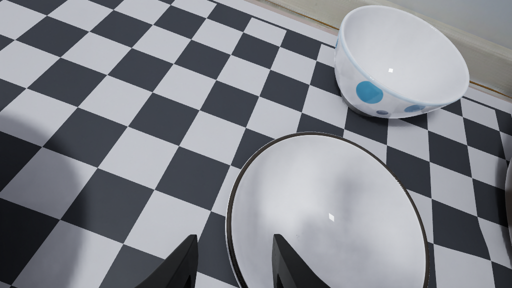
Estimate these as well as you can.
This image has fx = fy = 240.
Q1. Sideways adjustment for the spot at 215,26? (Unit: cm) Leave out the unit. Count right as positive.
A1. -2.6

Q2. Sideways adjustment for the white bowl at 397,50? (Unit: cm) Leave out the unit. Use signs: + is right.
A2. +16.6

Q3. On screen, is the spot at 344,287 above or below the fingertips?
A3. below

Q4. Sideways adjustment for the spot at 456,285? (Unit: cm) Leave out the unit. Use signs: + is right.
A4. +16.2

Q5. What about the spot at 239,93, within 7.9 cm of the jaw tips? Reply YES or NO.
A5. NO

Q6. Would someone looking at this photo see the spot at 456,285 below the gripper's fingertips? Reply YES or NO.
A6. YES

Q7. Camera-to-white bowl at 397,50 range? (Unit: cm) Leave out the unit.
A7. 25.5

